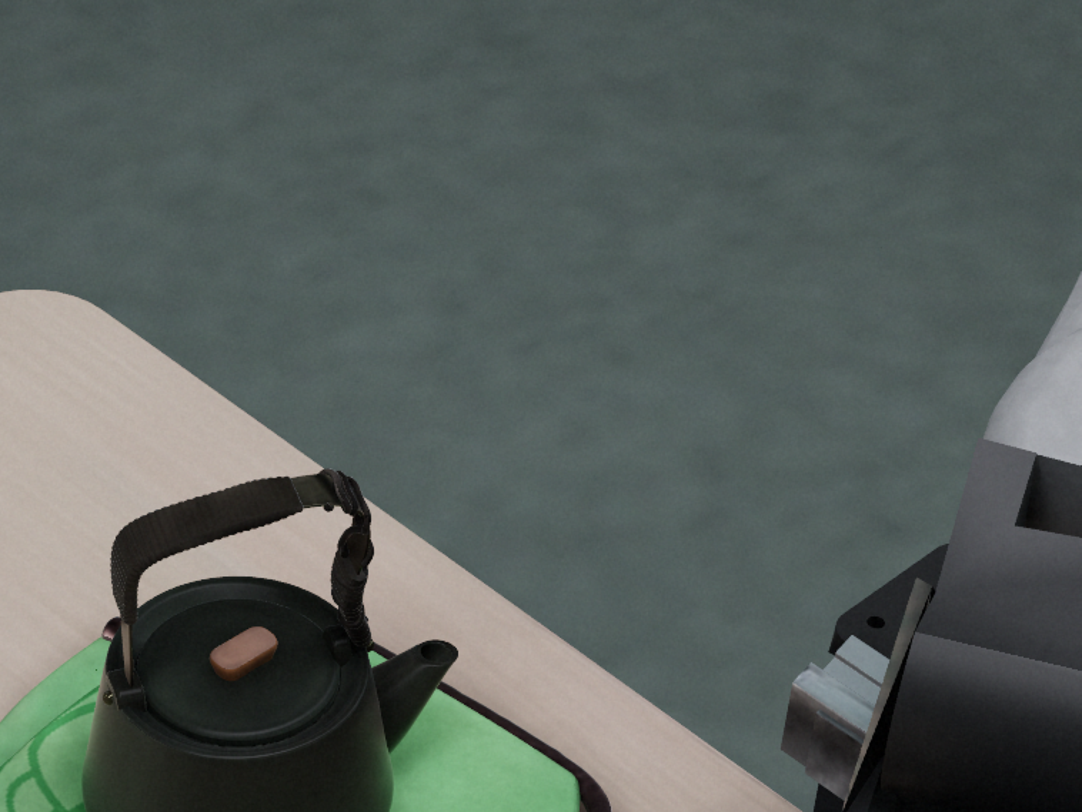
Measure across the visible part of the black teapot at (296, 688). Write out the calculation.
Actual span ≈ 9.9 cm
Opposite edges: (104, 663), (425, 706)
Span in the image = √((425 - 104)² + (706 - 663)²) = 324 px
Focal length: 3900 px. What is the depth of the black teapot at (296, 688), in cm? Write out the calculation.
Depth = focal length × actual span / span in the image = 3900 × 9.9 / 324 = 119.2 cm
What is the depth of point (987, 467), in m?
0.77
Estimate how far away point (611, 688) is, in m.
1.27
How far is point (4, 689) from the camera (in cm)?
125.5
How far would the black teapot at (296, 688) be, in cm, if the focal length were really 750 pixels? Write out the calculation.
Depth = focal length × actual span / span in the image = 750 × 9.9 / 324 = 22.9 cm
